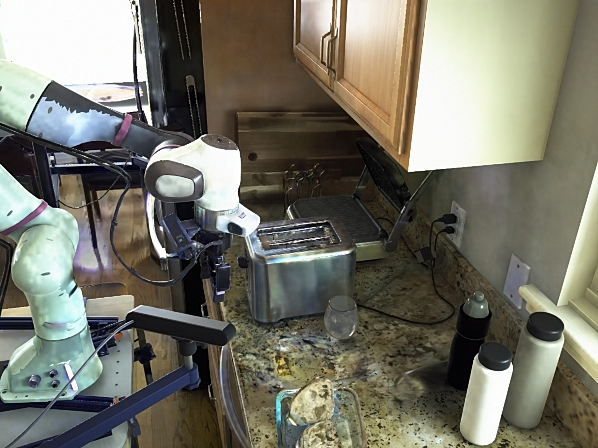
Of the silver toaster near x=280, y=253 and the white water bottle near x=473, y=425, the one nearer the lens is the white water bottle.
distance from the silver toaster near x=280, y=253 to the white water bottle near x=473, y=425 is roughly 56cm
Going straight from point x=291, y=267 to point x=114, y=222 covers 43cm.
